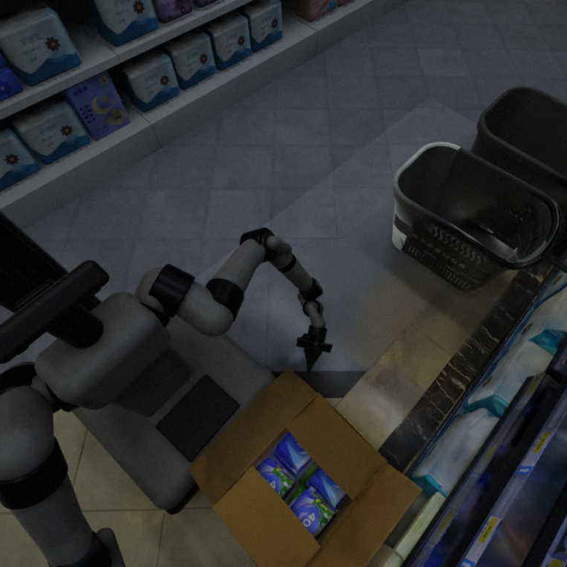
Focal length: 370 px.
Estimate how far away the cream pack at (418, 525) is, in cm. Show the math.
Actual span ≈ 15.9 cm
Edges: (398, 554), (441, 494)
Apparent span = √((441 - 398)² + (554 - 494)²) = 74 px
Distance from the camera = focal length × actual span / apparent span = 370 × 15.9 / 74 = 79.5 cm
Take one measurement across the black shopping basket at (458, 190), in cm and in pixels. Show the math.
Actual span ≈ 55.7 cm
Edges: (398, 169), (535, 265)
Apparent span = √((535 - 398)² + (265 - 169)²) = 167 px
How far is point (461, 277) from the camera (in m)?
1.414
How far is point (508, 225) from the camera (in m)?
1.438
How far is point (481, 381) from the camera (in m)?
1.192
